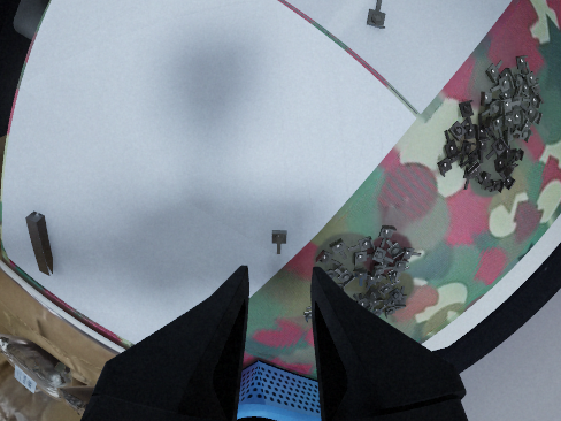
How far must the end effector move forward until its tips are level with the metal bar at (x=39, y=247), in centimeters? Leave out the unit. 3
How far must the end effector move forward until its tips are level with the white work board at (x=140, y=54), in centimeters? Leave out the unit. 4
How far must the end effector move forward until its tips are level with the large cardboard box at (x=27, y=309), in centimeters? Leave out the unit. 3
How far must the end effector move forward until its tips are level with the point at (x=128, y=68), in centimeters? Leave out the unit. 4
How far must the end effector move forward until its tips are level with the point at (x=474, y=48), in centimeters? Leave out the unit. 4
How far must the end effector move forward until its tips are level with the point at (x=488, y=158), in centimeters? Leave out the unit. 4
Gripper-to-large cardboard box at (x=27, y=309) alignment offset, please. In centimeters, please. left by 27, down by 11
